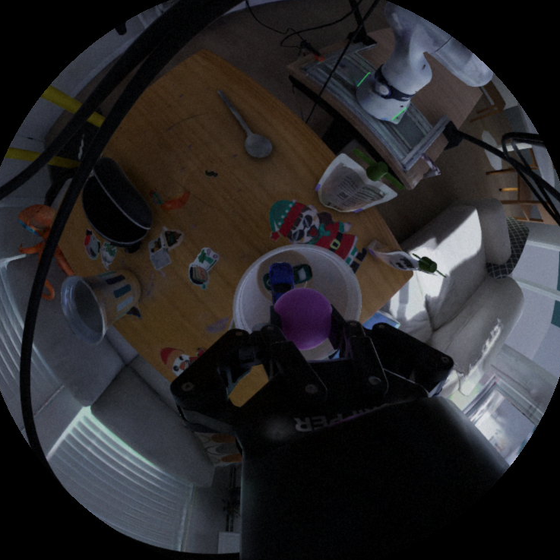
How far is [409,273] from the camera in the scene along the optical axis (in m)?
0.33

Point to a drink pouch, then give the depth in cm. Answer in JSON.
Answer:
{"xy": [339, 187], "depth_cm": 22.4}

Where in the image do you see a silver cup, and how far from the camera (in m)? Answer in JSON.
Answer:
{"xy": [90, 319], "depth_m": 0.218}

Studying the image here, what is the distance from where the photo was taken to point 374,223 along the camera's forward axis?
302 millimetres

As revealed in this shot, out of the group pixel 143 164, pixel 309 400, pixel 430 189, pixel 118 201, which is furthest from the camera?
pixel 430 189

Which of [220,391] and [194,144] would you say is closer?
[220,391]

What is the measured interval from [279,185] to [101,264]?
0.35 m

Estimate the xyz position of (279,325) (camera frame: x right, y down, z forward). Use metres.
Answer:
(0.000, 0.029, 0.129)

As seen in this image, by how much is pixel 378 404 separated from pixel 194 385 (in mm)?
72

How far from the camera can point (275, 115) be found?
0.25 metres

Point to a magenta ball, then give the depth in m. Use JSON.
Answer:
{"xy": [305, 311], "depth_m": 0.137}

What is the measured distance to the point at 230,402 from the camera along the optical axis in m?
0.07

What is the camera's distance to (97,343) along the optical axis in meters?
0.19

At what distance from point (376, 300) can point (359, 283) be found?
0.05 meters

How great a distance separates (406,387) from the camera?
0.07 metres

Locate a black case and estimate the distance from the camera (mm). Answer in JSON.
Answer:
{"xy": [111, 209], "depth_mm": 256}

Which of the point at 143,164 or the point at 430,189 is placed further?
the point at 430,189

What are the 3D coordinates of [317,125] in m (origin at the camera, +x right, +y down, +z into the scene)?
(0.244, -0.995, 1.057)

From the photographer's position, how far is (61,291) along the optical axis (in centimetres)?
16.7

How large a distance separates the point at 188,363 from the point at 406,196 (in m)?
1.57

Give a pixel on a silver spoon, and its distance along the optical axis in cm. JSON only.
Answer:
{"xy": [262, 145], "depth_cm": 25.7}

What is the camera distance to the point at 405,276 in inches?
12.94
